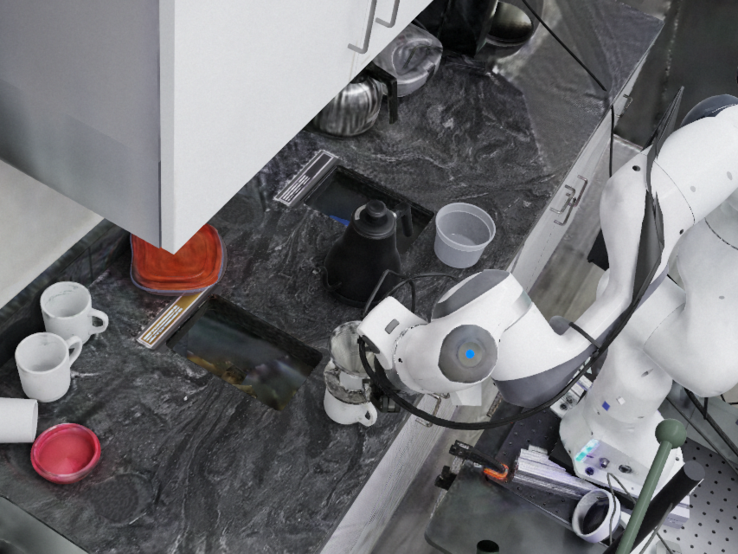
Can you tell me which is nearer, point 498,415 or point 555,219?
point 498,415

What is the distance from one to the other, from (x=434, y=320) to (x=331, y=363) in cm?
43.1

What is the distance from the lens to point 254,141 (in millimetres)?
1261

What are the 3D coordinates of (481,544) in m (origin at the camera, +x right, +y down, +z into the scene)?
(0.126, 0.299, 1.087)

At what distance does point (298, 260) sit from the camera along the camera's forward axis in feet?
6.037

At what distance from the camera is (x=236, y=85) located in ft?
3.722

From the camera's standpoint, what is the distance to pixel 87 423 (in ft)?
5.068

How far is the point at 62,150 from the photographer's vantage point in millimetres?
1179

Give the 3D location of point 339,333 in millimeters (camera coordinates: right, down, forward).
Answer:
(-47, 90, 1530)

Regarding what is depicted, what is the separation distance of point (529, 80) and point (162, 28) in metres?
1.507

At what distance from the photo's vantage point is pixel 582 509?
1693mm

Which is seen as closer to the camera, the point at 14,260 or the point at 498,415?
the point at 14,260

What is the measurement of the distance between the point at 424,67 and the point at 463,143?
198mm

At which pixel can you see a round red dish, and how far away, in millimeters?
[67,452], 1500 millimeters

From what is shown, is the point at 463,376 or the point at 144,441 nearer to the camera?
the point at 463,376

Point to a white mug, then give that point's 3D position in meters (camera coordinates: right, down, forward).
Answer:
[48,365], at (-0.529, 0.146, 1.592)

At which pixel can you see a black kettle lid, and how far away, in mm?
(381, 222), 1706 mm

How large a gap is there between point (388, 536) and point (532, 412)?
1.354 meters

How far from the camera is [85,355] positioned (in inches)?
64.08

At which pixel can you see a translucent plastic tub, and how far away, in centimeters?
(455, 234), 195.1 centimeters

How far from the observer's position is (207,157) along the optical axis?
1.156 meters
